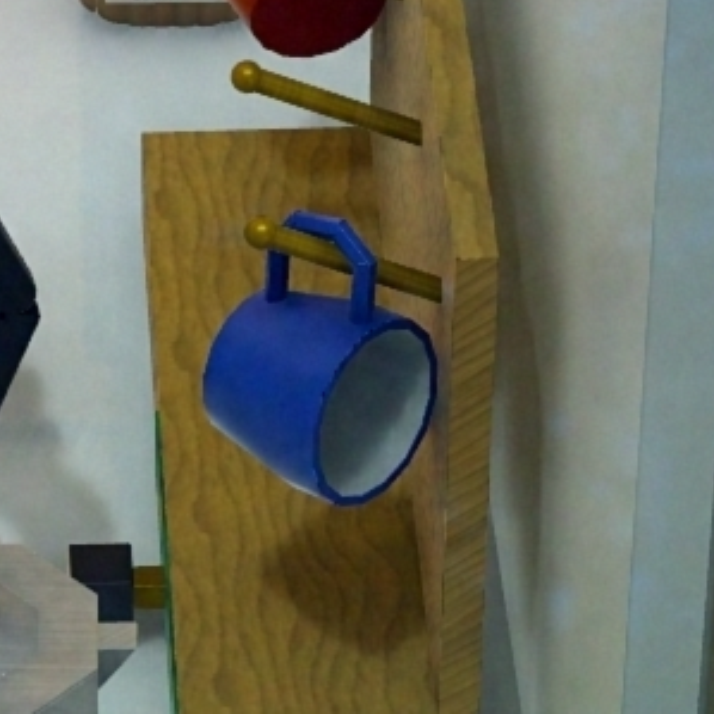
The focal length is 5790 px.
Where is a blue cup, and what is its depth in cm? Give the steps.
Position in the image: (325, 423)
Endpoints: (238, 305), (429, 418)
Size in the image = sqrt((429 - 238)**2 + (418 - 305)**2) = 222 px
True size ~ 5.3 cm
Depth = focal length * true size / size in the image = 5790 * 5.3 / 222 = 138.2 cm
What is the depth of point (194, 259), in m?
1.53
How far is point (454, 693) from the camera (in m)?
1.39
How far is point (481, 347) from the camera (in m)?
1.32
